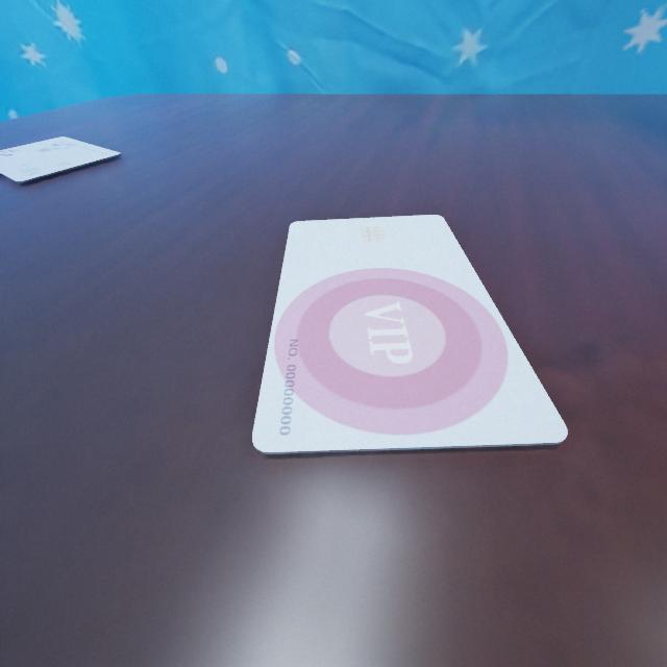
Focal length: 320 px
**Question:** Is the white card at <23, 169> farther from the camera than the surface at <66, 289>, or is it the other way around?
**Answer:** the white card at <23, 169>

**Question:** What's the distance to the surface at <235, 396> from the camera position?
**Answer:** 6.4 cm

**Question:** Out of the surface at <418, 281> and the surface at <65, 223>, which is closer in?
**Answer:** the surface at <418, 281>

